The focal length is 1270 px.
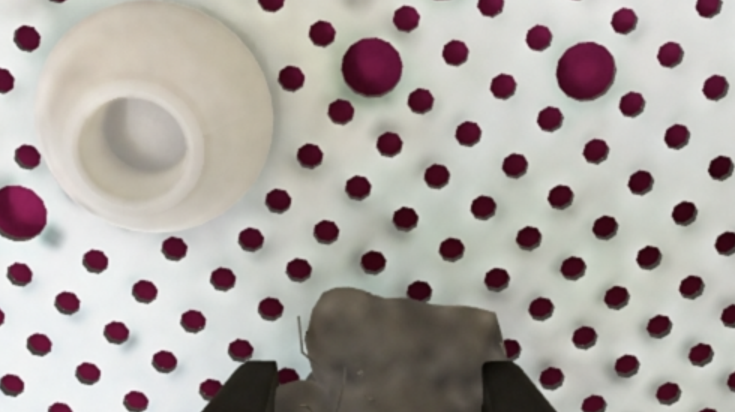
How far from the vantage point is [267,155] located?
0.119 meters

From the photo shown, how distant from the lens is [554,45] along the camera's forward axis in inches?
4.55

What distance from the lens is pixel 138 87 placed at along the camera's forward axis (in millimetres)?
105

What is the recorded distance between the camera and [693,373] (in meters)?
0.125

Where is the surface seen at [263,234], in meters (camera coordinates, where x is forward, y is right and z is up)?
(0.121, -0.010, -0.003)

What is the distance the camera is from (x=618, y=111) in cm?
11.7

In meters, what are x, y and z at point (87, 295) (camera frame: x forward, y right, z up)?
(0.124, -0.027, -0.009)

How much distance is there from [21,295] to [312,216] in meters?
0.029

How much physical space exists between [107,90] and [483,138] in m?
0.035

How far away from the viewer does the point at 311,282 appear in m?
0.123

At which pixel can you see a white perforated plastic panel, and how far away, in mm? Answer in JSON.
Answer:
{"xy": [203, 116], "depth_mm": 106}

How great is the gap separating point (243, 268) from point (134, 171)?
1.5 cm

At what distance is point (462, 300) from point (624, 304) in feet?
0.052

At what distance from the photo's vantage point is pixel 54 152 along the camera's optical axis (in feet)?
0.356

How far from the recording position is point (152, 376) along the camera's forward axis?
12.6 cm
